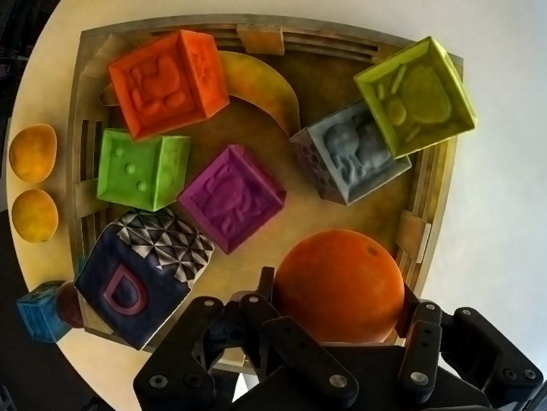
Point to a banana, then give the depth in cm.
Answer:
(270,96), 19.7 cm

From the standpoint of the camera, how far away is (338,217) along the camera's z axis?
0.237 metres

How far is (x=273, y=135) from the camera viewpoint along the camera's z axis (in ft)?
0.748

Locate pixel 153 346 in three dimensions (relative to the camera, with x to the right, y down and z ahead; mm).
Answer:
(-111, 126, 223)

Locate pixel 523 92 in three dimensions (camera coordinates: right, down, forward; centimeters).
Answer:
(25.7, -12.5, 20.1)

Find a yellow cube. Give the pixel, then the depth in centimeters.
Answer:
(404,98), 13.8 centimeters

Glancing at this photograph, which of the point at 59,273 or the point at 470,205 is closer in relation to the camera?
the point at 470,205

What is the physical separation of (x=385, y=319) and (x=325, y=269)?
0.122 feet

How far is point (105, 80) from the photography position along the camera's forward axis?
0.700ft

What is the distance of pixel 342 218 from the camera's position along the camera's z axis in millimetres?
237

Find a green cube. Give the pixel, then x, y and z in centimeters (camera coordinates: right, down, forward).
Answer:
[155, 168], at (-8.1, -2.6, 18.6)

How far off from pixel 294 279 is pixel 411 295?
63mm

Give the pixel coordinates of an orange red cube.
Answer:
(148, 101)

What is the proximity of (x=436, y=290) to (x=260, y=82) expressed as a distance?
251 mm

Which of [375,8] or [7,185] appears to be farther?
[7,185]

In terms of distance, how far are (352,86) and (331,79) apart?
0.018 meters

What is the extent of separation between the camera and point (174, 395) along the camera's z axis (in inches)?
2.43

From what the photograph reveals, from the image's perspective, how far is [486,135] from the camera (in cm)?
21.6

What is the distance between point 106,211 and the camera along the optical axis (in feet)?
0.827

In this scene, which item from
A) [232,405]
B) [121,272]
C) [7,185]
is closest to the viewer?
[232,405]

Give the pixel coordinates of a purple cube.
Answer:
[214, 205]

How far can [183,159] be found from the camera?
0.760 ft
